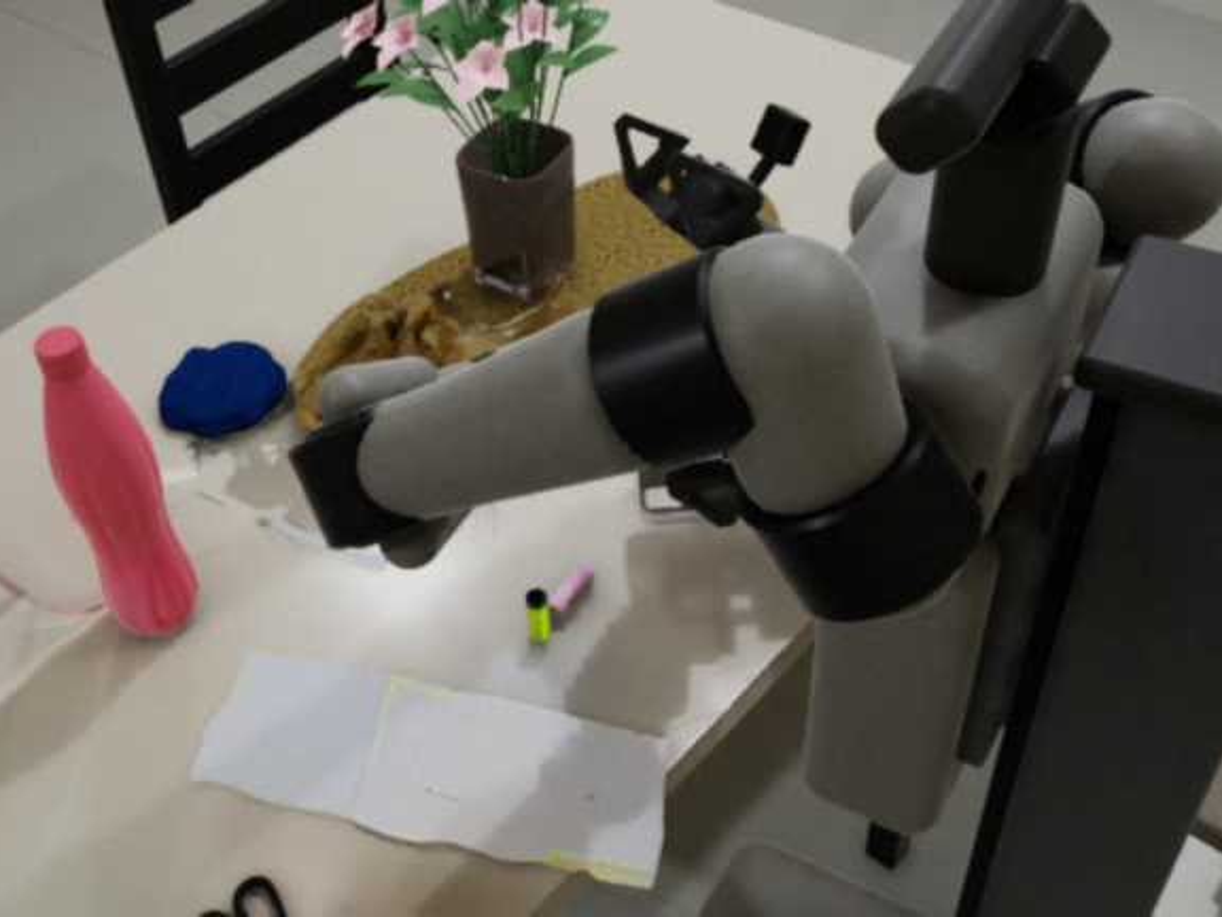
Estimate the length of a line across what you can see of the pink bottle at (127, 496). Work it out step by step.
Actual size ≈ 7.1 cm
Endpoints: (76, 519), (163, 482)
Size in the image = √((163 − 76)² + (519 − 482)²) = 95 px
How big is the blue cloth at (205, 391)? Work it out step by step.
Actual size ≈ 12.2 cm
Endpoints: (159, 399), (286, 380)
Size in the image = √((286 − 159)² + (399 − 380)²) = 128 px
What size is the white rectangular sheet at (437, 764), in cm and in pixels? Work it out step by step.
Actual size ≈ 36.0 cm
Endpoints: (214, 715), (663, 814)
Size in the image = √((663 − 214)² + (814 − 715)²) = 460 px
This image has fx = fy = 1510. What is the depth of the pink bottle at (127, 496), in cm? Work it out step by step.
Distance from the camera = focal length × actual size / size in the image = 1510 × 7.1 / 95 = 112.9 cm
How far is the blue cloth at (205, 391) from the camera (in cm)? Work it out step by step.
Distance from the camera = focal length × actual size / size in the image = 1510 × 12.2 / 128 = 143.9 cm
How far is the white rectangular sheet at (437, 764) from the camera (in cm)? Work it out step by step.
Distance from the camera = focal length × actual size / size in the image = 1510 × 36.0 / 460 = 118.2 cm
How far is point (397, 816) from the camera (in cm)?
111.1
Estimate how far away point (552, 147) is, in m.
1.483
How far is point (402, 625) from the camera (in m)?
1.243
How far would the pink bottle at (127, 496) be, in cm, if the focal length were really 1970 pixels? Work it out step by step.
Distance from the camera = focal length × actual size / size in the image = 1970 × 7.1 / 95 = 147.2 cm
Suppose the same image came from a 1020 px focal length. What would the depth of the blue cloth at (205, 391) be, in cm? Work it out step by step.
Distance from the camera = focal length × actual size / size in the image = 1020 × 12.2 / 128 = 97.2 cm
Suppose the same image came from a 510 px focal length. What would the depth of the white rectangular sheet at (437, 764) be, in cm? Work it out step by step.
Distance from the camera = focal length × actual size / size in the image = 510 × 36.0 / 460 = 39.9 cm
